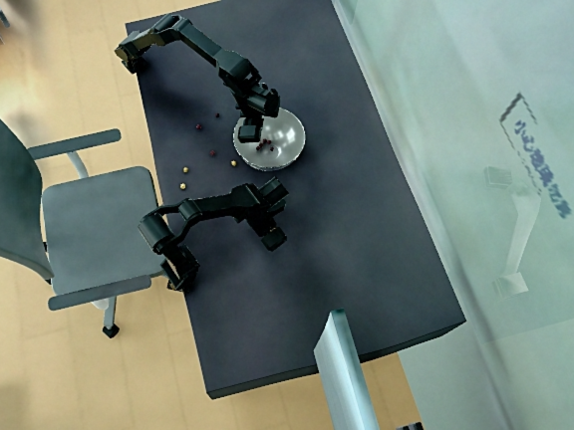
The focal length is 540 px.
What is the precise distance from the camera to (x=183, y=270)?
135.3 centimetres

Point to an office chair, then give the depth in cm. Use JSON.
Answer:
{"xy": [85, 241], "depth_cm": 191.6}

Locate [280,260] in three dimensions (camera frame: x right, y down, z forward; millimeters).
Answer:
(-19, 128, 1536)

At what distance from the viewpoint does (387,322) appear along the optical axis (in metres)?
1.49

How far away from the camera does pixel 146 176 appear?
2.03 m

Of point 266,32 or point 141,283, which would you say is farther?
point 266,32

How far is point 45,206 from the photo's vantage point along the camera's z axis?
1962 millimetres

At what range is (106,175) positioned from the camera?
2.02m

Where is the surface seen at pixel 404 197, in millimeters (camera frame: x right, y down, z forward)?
(346, -52, 1636)

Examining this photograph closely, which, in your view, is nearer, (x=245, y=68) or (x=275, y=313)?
(x=245, y=68)

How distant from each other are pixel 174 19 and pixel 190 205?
0.59m

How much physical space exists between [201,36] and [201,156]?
1.287ft

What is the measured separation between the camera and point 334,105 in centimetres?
175.4

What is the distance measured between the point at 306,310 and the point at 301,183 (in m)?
0.38

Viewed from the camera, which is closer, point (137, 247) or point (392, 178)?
point (392, 178)

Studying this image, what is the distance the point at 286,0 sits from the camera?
1918mm

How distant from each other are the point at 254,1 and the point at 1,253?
46.50 inches

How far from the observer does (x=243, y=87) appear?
4.541 ft
